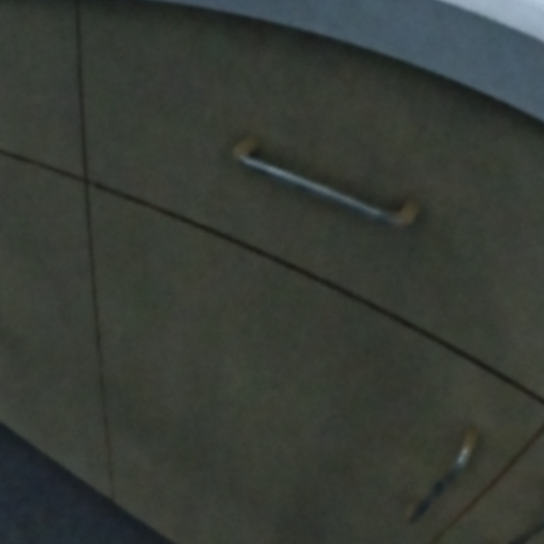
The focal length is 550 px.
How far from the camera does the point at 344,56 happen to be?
0.904 feet

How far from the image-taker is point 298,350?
1.317ft

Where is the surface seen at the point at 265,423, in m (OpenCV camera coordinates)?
(-0.004, 0.132, 0.465)

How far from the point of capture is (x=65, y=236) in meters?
0.46

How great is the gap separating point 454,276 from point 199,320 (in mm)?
213

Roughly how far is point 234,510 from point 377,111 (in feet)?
1.53

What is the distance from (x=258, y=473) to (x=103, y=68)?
39.0cm

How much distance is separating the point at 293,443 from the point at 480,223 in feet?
0.87

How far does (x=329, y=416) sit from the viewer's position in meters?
0.42

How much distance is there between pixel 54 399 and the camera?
0.66 meters

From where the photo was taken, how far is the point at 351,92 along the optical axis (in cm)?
28.5

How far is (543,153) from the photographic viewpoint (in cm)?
25.1

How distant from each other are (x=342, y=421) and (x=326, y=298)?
0.11m

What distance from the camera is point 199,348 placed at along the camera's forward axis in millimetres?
456

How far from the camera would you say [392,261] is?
0.33 meters

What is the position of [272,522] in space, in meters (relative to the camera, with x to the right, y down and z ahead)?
(0.008, 0.269, 0.548)

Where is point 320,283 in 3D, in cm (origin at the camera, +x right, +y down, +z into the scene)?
(3.2, 0.7, 36.2)

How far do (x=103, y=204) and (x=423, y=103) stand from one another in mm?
259
